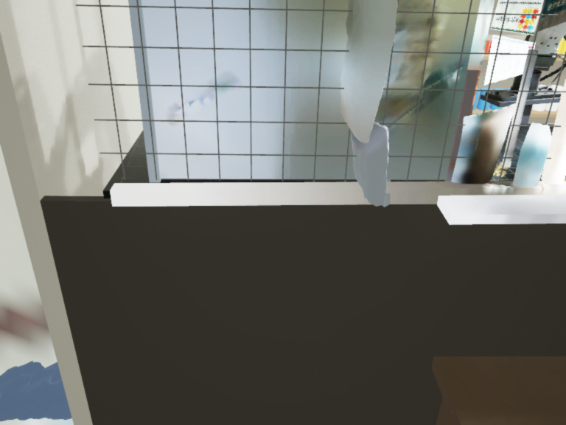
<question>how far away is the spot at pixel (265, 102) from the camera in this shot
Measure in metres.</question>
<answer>Roughly 0.800 metres from the viewpoint.</answer>
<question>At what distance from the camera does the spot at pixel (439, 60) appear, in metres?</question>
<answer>Roughly 0.779 metres from the viewpoint.</answer>
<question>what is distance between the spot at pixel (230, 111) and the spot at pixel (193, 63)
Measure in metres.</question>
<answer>About 0.093 metres apart.</answer>
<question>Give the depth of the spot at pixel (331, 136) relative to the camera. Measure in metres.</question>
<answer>I'd estimate 0.831 metres.</answer>
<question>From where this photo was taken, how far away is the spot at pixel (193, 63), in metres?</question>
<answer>Roughly 0.767 metres.</answer>
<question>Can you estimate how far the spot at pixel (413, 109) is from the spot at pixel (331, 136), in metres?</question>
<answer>0.139 metres or so.</answer>
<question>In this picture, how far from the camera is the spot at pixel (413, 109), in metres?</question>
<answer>Looks like 0.815 metres.</answer>
